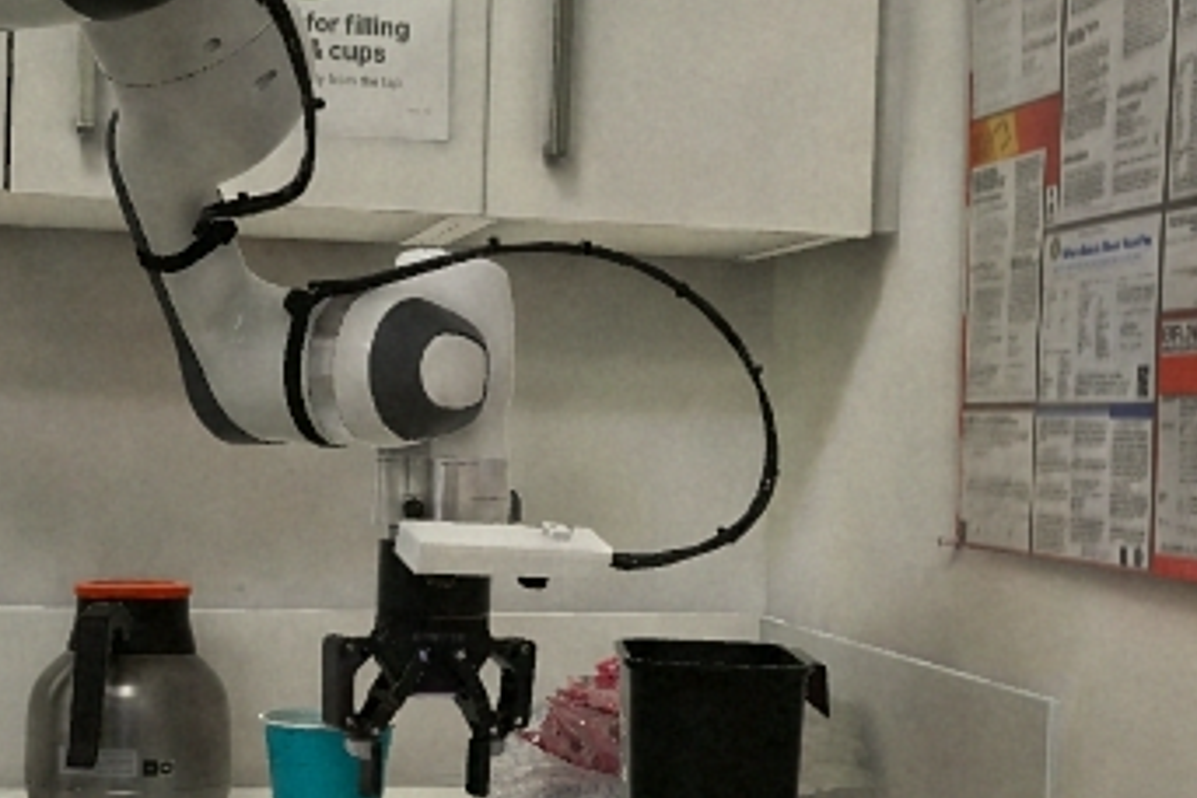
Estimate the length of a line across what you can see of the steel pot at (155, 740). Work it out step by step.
Real span ≈ 15.7 cm
Edges: (28, 708), (231, 708)
Span in pixels = 231 - 28 = 203 px
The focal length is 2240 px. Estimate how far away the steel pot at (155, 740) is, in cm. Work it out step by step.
Distance = focal length · real span / span in pixels = 2240 · 15.7 / 203 = 173.2 cm
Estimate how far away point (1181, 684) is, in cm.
127.9
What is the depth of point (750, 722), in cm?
146.7
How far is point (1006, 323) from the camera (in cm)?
152.9
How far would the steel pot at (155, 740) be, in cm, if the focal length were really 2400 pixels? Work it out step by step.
Distance = focal length · real span / span in pixels = 2400 · 15.7 / 203 = 185.6 cm
